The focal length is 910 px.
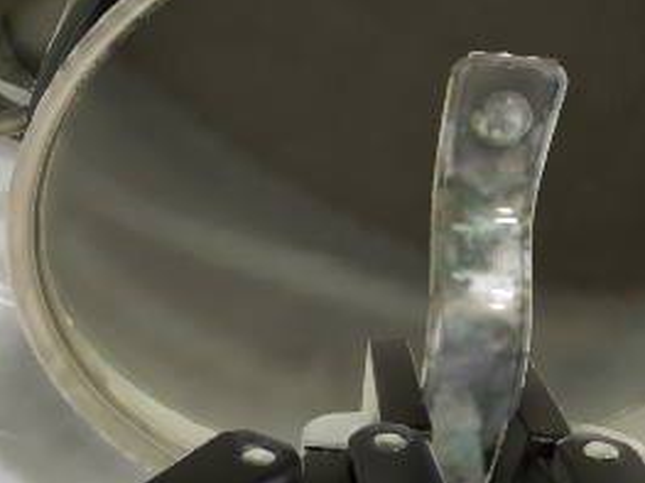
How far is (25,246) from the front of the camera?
0.572 ft

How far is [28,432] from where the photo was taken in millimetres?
319

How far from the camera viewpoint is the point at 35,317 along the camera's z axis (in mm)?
185

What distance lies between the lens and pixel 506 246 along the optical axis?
0.469 ft

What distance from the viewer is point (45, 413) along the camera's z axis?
0.33 meters

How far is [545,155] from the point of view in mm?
145

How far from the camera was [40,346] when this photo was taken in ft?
0.62
